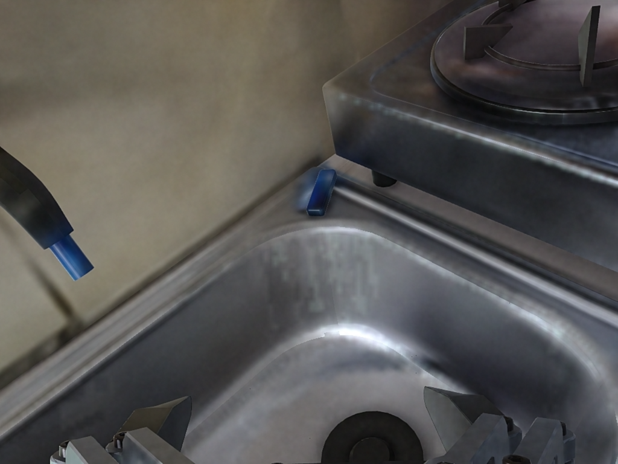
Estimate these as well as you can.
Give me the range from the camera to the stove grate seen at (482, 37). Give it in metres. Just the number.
0.469
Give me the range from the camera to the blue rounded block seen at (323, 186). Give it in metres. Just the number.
0.578
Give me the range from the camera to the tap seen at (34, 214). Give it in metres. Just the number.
0.302
